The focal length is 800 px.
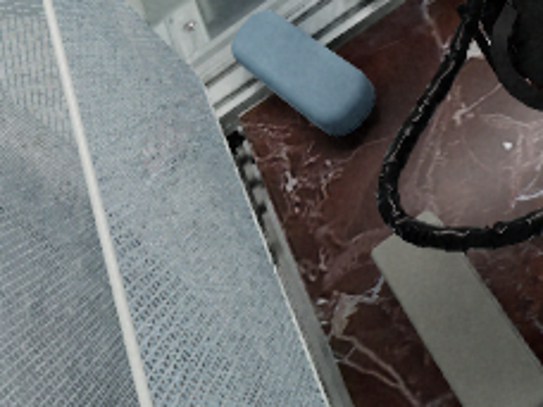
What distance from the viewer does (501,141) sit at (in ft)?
2.051

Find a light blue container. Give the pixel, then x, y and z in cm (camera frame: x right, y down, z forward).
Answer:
[339, 110], at (5.7, -7.7, 67.4)

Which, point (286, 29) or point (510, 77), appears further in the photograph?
point (286, 29)

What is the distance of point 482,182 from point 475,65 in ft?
0.343

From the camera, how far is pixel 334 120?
2.219 ft

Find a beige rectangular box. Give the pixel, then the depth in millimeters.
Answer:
[506, 393], 524 millimeters

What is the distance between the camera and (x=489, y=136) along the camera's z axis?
63.2 centimetres

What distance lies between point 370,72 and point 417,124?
33.8cm

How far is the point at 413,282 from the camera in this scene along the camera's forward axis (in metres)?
0.586

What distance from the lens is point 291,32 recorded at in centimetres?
73.0

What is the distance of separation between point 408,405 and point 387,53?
0.307 m

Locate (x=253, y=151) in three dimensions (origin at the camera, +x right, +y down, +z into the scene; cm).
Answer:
(-1.6, -4.8, 74.9)

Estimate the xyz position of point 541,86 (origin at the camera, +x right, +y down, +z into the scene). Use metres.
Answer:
(0.123, -0.053, 0.365)

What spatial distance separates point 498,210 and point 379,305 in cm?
11.7

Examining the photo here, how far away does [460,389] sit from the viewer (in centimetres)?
54.1

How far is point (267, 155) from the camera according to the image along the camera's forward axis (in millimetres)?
738

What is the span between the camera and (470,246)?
1.075ft

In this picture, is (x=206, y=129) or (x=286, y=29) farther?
(x=286, y=29)
